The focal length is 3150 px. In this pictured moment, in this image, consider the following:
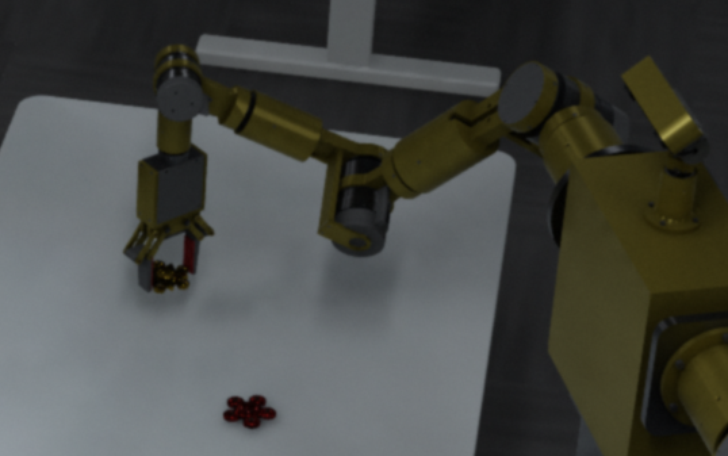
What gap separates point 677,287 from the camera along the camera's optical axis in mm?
3661

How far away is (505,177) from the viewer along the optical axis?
4942 mm

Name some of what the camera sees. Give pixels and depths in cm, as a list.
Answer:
- red fidget spinner (249, 409): 436.9 cm

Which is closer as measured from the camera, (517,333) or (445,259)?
(445,259)

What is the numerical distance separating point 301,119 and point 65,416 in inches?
20.59

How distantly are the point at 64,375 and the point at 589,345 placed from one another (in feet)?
2.920

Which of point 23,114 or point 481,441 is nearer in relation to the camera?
point 23,114

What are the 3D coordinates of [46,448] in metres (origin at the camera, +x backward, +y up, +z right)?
(-4.283, -0.300, -0.431)

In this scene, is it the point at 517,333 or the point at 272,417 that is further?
the point at 517,333

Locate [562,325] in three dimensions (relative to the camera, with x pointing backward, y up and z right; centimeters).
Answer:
(-397.3, -12.3, 25.0)

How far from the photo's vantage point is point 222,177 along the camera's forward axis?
16.026 feet

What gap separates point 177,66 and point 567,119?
0.550 meters

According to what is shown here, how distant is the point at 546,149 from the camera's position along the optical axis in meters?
4.070

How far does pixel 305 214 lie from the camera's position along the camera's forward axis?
481.4cm

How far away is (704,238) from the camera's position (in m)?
3.753

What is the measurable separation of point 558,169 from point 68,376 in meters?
0.822

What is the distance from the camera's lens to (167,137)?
4345mm

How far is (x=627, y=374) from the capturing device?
3751 millimetres
